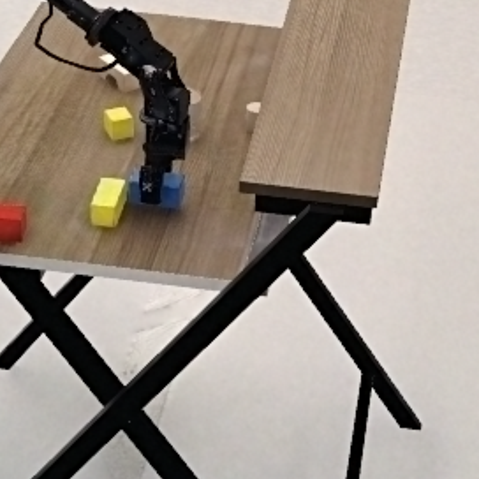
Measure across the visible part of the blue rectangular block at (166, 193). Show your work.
Actual span ≈ 4.1 cm
Edge pixels: (165, 207), (169, 172)
Apparent span = √((169 - 165)² + (207 - 172)²) = 35 px
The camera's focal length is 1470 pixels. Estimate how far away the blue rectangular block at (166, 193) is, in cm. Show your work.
Depth = focal length · actual span / apparent span = 1470 · 4.1 / 35 = 172.2 cm
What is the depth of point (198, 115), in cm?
184.9
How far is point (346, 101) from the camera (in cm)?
171.5
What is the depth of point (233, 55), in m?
2.081
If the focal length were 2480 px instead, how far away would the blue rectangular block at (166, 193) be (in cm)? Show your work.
Depth = focal length · actual span / apparent span = 2480 · 4.1 / 35 = 290.5 cm
